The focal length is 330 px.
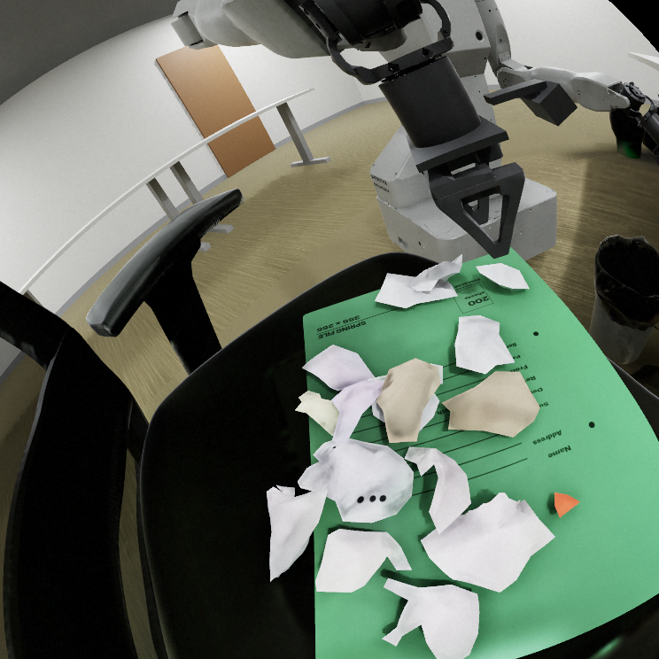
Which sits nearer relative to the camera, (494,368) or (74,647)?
(74,647)

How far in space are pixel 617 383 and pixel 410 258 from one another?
0.909 feet

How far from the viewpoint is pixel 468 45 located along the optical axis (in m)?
0.563

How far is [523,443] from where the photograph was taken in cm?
19.1

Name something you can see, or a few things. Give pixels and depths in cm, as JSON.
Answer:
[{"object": "beige paper scrap", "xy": [473, 411], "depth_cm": 21.1}, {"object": "white curved paper strip", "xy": [451, 492], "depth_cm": 16.5}, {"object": "bin", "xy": [616, 328], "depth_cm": 59.3}, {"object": "white paper scrap", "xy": [507, 274], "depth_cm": 28.9}]

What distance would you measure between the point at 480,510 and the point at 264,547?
0.155 metres

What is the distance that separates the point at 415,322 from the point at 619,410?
0.199 metres

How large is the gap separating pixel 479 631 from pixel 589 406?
0.165 m

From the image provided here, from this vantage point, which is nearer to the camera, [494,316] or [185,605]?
[185,605]

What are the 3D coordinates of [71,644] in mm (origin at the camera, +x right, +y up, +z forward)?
(-141, -179, 81)

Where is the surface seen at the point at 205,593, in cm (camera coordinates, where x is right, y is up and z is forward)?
(-8.9, -20.2, 18.3)

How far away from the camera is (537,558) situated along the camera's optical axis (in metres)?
0.135

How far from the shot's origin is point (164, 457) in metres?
0.300

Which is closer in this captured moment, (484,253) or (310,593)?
(310,593)

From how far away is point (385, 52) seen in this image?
74.6 cm

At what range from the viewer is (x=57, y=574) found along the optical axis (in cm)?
11.3

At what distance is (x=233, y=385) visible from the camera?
344 mm

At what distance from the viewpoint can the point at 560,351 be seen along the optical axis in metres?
0.227
